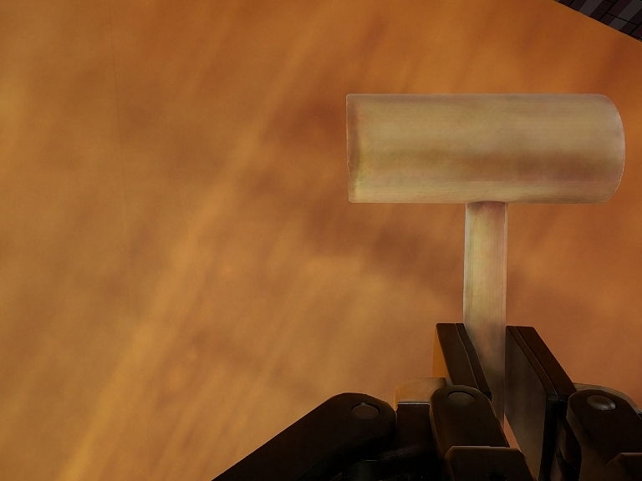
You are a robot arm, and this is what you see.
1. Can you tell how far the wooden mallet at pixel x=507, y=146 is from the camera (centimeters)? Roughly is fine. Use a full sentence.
The wooden mallet at pixel x=507, y=146 lies at roughly 15 centimeters from the camera.
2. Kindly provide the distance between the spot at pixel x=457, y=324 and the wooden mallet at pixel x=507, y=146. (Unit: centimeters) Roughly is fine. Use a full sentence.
In the real scene, the spot at pixel x=457, y=324 and the wooden mallet at pixel x=507, y=146 are separated by 5 centimeters, point to point.
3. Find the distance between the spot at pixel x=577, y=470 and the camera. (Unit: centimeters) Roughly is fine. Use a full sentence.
The estimated depth of the spot at pixel x=577, y=470 from the camera is 12 centimeters.
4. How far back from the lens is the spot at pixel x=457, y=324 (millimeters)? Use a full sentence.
From the viewpoint of this photo, the spot at pixel x=457, y=324 is 160 millimeters away.
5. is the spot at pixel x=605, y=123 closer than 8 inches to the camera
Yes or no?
yes
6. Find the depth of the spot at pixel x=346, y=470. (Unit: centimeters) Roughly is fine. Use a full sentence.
Looking through the camera, the spot at pixel x=346, y=470 is about 11 centimeters away.
